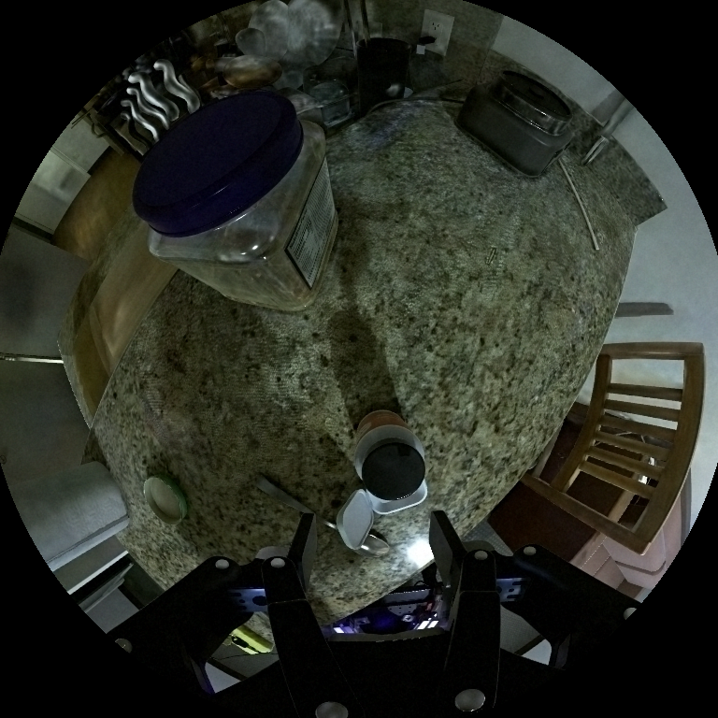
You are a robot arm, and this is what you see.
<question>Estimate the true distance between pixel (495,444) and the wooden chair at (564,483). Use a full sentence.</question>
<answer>The real-world distance between pixel (495,444) and the wooden chair at (564,483) is approximately 0.511 m.</answer>
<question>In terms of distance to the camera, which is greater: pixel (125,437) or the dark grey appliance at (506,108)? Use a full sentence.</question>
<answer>In terms of distance to the camera, between pixel (125,437) and the dark grey appliance at (506,108) the larger belongs to pixel (125,437).</answer>
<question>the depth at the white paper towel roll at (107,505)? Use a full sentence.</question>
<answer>The distance from the camera to the white paper towel roll at (107,505) is 0.209 m.</answer>
